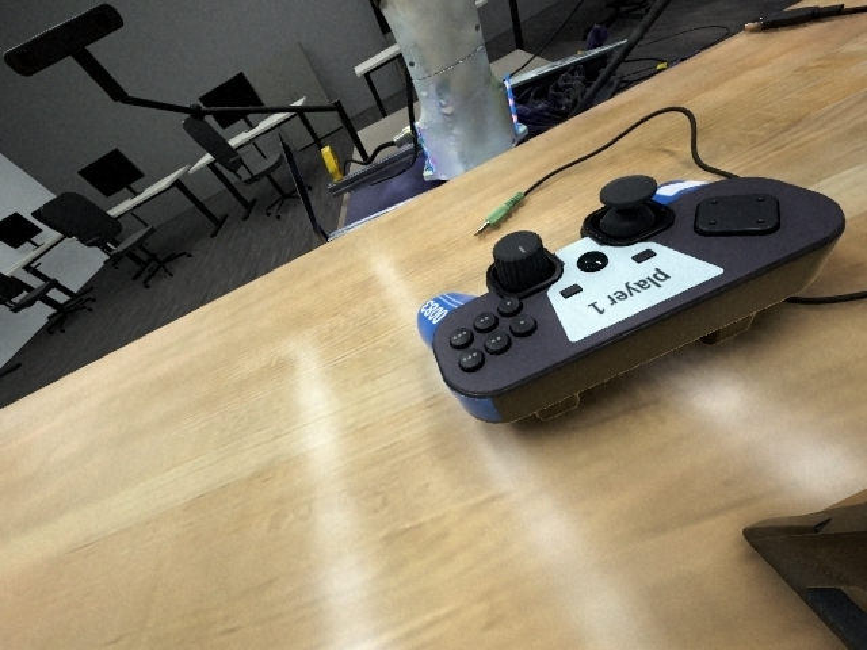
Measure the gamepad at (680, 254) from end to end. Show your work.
Real span: about 13.8 cm
Edge pixels: (437, 364), (819, 192)
Apparent span = sqrt((819 - 437)^2 + (364 - 192)^2) = 419 px
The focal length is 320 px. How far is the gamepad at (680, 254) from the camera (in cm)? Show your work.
Distance = focal length * real span / apparent span = 320 * 13.8 / 419 = 10.5 cm
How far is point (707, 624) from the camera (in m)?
0.084
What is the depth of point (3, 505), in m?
0.250
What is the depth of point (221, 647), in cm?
12.5
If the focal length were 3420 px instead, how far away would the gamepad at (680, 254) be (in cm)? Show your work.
Distance = focal length * real span / apparent span = 3420 * 13.8 / 419 = 112.6 cm
